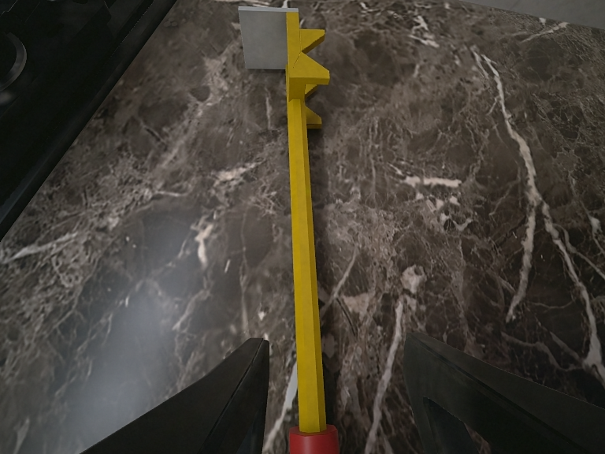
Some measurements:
Along the viewing direction, how far away is point (242,362)? I need it in cm. Just the number.
Answer:
6
Estimate depth: point (64,197). I need it in cm. Just the number.
Answer:
18
For the log: distance between the stick at (276,27) and point (591,443)? I need it in cm. Just the number.
Answer:
24
quick q: point (528,300) farther from cam than the stick at (276,27)? Write 1 for yes and 0 for no.
Answer:
0
